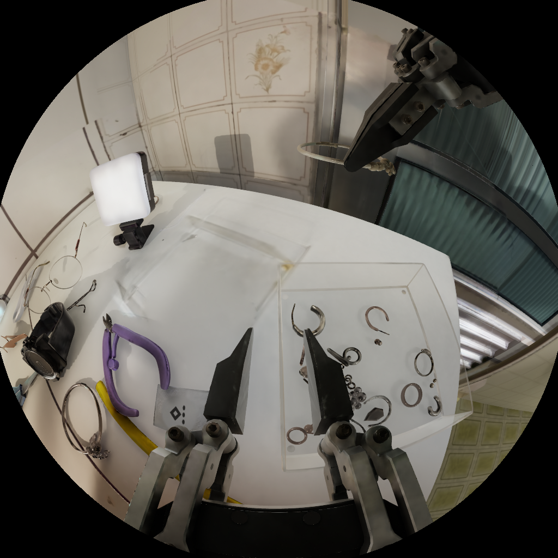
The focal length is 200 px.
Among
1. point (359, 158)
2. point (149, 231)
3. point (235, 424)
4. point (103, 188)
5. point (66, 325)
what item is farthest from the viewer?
point (149, 231)

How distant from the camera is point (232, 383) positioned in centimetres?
7.1

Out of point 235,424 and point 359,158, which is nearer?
point 235,424

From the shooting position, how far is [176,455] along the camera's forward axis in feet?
0.127

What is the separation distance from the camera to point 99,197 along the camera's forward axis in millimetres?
138

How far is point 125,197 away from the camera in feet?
0.488

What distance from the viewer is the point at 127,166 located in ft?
0.427

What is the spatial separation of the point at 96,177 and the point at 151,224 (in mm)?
102

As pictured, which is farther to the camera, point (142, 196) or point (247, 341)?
point (142, 196)

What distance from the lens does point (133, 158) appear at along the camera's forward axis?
0.418 ft

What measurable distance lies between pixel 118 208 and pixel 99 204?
1.09 inches

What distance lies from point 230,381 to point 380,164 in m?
0.135

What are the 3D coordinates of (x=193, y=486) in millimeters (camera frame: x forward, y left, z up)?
(28, 22, -54)

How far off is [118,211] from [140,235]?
0.040 metres

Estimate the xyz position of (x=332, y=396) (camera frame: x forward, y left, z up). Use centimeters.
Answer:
(6.5, -2.0, -4.5)

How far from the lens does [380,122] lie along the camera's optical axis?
0.202 ft

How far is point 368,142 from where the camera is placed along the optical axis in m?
0.075
